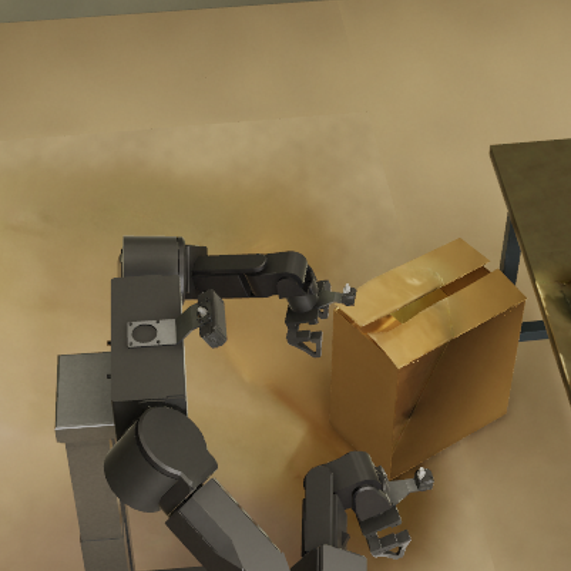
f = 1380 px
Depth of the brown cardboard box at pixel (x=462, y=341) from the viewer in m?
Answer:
~3.41 m
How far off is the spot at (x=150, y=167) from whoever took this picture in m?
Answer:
~4.51 m
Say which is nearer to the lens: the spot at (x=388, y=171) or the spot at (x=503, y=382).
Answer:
the spot at (x=503, y=382)
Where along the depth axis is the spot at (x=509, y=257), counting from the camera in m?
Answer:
~3.51 m
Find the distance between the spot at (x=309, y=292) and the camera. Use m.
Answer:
~2.60 m
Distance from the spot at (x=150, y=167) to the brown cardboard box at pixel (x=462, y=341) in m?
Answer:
~1.50 m
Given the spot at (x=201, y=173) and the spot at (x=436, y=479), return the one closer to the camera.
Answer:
the spot at (x=436, y=479)
